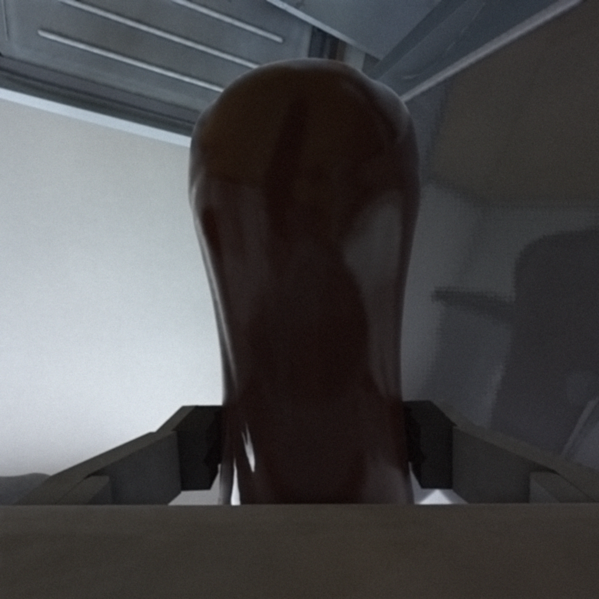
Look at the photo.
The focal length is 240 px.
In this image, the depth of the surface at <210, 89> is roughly 0.417 metres.
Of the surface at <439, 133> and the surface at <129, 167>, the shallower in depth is the surface at <439, 133>.
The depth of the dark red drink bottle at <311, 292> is 0.048 metres.
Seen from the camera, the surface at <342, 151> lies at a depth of 0.043 metres.
